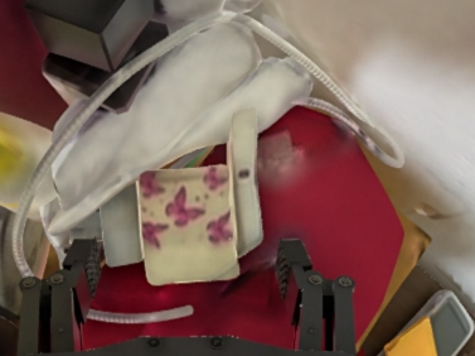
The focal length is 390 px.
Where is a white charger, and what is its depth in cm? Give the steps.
Position in the image: (163, 230)
Opposite edges: (158, 169), (228, 278)
Size in the image = sqrt((228 - 158)^2 + (278 - 169)^2) = 130 px
Actual size ≈ 5.1 cm
Distance from the camera = focal length * actual size / size in the image = 390 * 5.1 / 130 = 15.3 cm
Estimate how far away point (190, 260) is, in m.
0.145
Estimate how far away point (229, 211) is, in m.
0.150
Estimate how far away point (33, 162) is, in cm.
12.5
